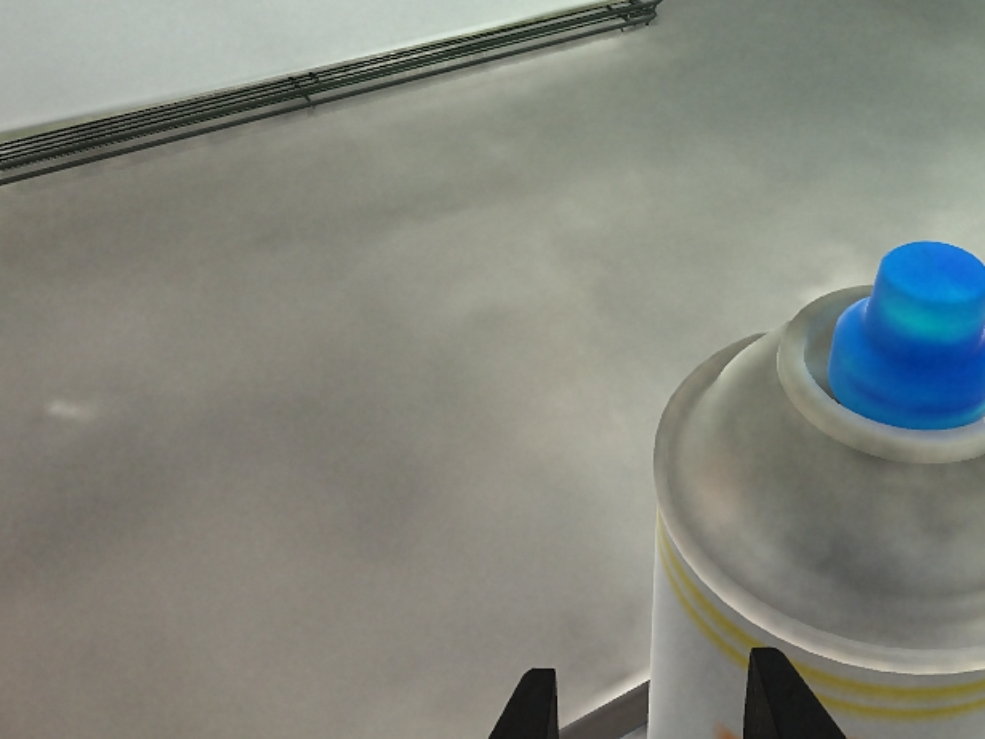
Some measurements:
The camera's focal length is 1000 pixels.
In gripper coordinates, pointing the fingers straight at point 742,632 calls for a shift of 13 mm right and 11 mm down.
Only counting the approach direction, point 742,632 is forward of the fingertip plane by 20 mm.
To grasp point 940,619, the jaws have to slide right.
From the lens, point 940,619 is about 126 mm away.
